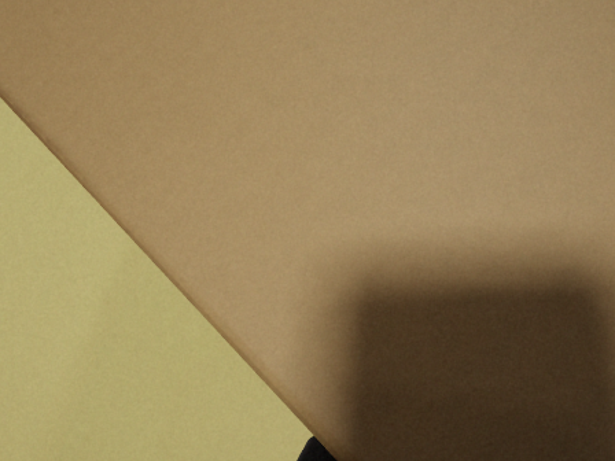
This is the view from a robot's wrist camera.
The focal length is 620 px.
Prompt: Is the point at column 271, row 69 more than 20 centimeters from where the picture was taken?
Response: nope

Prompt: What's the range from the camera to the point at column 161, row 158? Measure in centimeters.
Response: 12 centimeters

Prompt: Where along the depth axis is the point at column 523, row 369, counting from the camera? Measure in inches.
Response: 3 inches

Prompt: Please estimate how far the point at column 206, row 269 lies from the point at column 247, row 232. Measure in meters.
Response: 0.01 meters

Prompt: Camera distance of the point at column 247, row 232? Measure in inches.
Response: 4 inches

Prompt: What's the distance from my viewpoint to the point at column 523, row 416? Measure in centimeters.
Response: 8 centimeters

